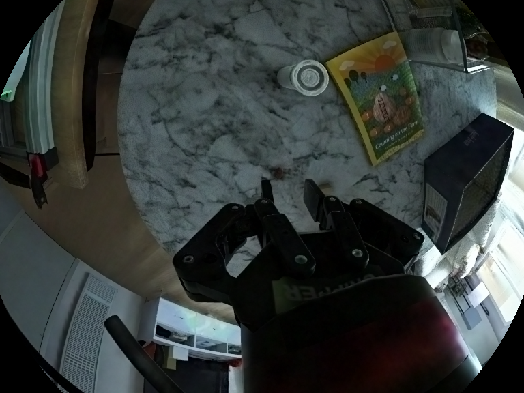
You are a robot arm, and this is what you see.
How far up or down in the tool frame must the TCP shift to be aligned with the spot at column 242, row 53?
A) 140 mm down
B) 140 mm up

B

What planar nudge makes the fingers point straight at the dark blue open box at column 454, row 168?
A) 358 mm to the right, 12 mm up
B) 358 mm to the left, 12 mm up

A

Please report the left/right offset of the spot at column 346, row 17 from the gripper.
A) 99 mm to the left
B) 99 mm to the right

B

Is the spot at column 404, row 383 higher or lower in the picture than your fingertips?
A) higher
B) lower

B

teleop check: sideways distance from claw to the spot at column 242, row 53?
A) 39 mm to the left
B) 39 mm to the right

A

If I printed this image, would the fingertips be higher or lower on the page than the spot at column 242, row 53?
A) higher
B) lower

B

